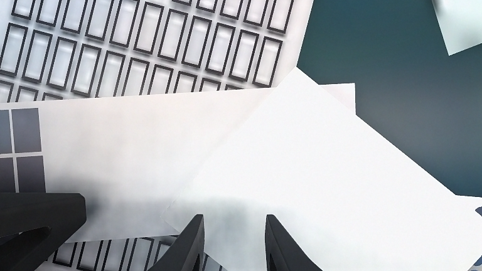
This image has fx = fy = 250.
The grey rectangular label located at 29,132 lies roughly 12.1 cm from the fingertips.
The round sticker sheet located at 472,202 lies roughly 14.0 cm from the fingertips.
The spot at pixel 480,250 lies roughly 14.6 cm from the fingertips.
The spot at pixel 332,116 lies roughly 7.9 cm from the fingertips.
The spot at pixel 208,91 lies roughly 7.1 cm from the fingertips.
